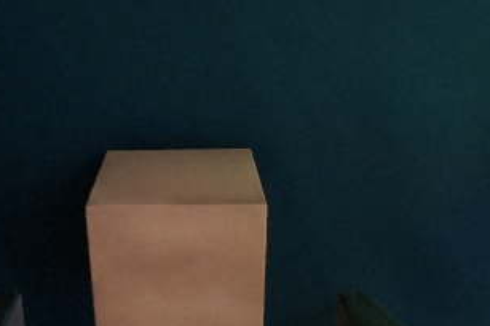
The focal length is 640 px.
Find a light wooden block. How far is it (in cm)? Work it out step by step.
Pixel: (171, 288)
Endpoints: (89, 254), (264, 254)
Size in the image = 264 - 89 = 175 px
Physical size ≈ 5.8 cm
Depth = focal length × physical size / size in the image = 640 × 5.8 / 175 = 21.2 cm
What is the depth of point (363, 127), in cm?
25.6
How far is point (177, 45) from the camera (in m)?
0.243
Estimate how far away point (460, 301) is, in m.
0.289
